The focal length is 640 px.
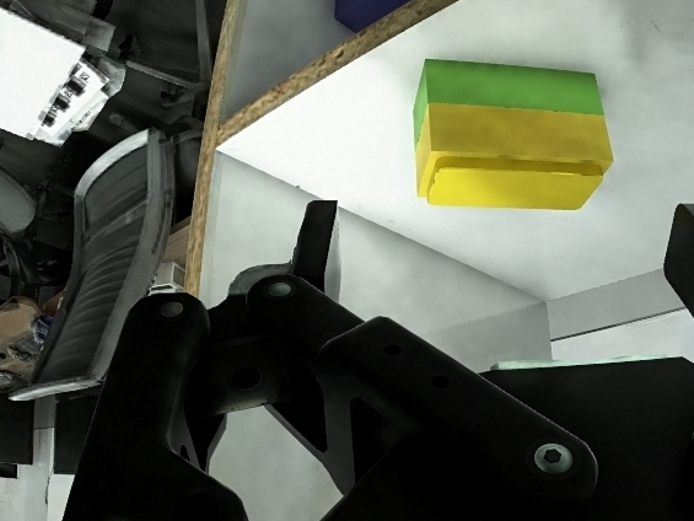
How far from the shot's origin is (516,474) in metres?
0.07

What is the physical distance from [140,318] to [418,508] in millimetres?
56

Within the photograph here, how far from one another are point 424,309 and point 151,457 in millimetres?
280

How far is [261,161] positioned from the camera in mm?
278

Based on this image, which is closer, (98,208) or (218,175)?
(218,175)

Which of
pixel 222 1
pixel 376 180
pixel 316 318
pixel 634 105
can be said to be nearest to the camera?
pixel 316 318

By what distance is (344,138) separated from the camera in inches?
10.27

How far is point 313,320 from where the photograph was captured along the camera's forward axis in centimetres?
10.2

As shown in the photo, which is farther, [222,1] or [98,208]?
[222,1]

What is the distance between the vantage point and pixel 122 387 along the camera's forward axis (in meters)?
0.09

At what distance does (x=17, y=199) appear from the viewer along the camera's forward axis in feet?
5.42

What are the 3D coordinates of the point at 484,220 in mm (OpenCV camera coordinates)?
(73, -21, 333)

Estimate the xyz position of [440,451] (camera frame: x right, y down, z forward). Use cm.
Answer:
(1.1, 2.4, 7.6)

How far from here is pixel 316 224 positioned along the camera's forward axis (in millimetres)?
137

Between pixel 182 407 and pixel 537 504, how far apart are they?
0.05m

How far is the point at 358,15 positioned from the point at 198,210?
168 mm

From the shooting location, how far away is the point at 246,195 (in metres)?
0.28
